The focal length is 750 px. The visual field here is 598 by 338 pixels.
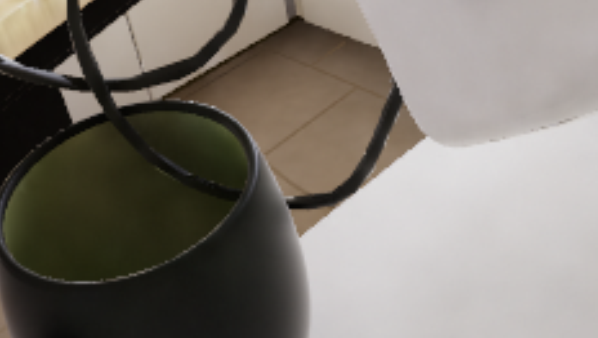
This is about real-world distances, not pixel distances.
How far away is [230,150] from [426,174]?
0.147 m

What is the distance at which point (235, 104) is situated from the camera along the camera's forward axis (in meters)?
1.772

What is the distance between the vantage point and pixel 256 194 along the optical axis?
0.221 metres

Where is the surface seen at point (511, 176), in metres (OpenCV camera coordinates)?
(0.102, 0.003, 0.376)

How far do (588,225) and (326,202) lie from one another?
15.2 cm

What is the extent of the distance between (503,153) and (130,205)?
0.194 meters

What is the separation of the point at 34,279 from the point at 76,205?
80 millimetres

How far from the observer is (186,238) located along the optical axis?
315mm

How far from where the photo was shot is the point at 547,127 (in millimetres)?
144

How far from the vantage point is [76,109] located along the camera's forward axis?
1566mm

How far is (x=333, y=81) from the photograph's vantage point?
1793 mm

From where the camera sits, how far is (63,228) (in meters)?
0.281

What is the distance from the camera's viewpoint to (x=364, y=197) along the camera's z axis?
37.7cm

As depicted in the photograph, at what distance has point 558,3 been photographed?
128 millimetres

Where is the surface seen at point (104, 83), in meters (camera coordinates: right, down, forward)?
(-0.067, -0.029, 0.249)

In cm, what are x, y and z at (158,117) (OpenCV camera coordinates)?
(-5.1, -1.9, 26.6)
